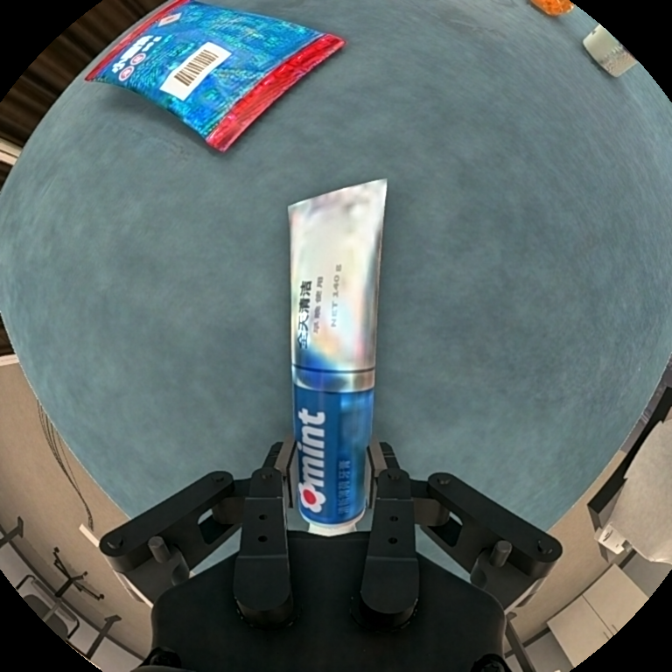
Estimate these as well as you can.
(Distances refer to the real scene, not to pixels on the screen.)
The spot at (523, 206) and the spot at (410, 37) are 0.161 m apart.
The range from the camera to the spot at (509, 423) is 0.152 m.
The segment joining the spot at (405, 317) and the spot at (518, 90) has a length of 0.213 m.
The depth of the spot at (518, 90) is 0.127 m.
In the depth comparison of the spot at (164, 354) and the spot at (256, 490), the closer one is the spot at (256, 490).
In this image, the depth of the spot at (405, 317) is roughly 0.145 m.
The spot at (164, 354) and the spot at (256, 490) are 0.105 m apart.
